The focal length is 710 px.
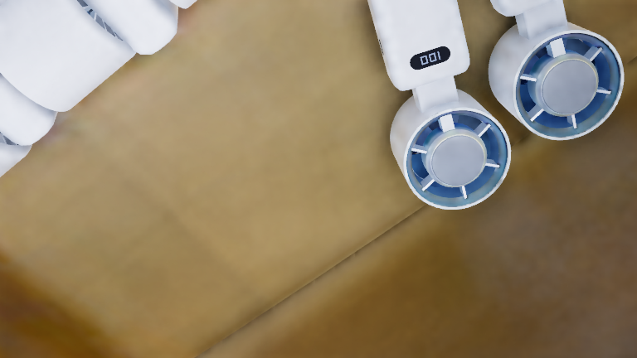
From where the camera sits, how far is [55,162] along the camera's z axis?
1.315 ft

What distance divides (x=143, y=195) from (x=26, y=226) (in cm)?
7.1

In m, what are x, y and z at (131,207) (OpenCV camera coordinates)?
(-0.110, 0.017, 0.420)

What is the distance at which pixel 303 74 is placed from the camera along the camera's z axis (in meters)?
0.392

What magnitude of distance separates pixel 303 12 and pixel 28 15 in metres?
0.135

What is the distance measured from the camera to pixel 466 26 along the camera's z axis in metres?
0.389

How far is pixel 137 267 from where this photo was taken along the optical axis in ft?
1.448

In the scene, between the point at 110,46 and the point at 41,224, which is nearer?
the point at 110,46

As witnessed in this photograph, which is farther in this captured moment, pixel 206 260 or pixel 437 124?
pixel 206 260

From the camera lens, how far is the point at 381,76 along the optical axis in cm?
39.8

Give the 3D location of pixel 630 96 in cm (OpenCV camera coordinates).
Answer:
(17.1, -4.5, 39.2)

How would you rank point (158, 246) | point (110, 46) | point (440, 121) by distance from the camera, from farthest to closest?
point (158, 246) → point (440, 121) → point (110, 46)

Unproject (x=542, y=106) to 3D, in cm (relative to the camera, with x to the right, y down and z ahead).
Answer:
(11.3, -3.7, 36.2)

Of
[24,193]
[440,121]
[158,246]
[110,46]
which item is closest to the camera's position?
[110,46]

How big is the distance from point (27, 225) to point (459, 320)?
9.92 inches

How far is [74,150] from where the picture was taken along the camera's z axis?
15.69 inches

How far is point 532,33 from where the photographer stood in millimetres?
357

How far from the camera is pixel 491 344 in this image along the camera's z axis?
33.9 cm

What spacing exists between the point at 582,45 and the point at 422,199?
4.48 inches

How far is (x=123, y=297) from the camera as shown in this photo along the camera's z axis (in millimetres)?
451

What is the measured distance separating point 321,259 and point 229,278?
6.0cm

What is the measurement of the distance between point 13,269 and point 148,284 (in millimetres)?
80

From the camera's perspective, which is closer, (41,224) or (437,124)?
(437,124)
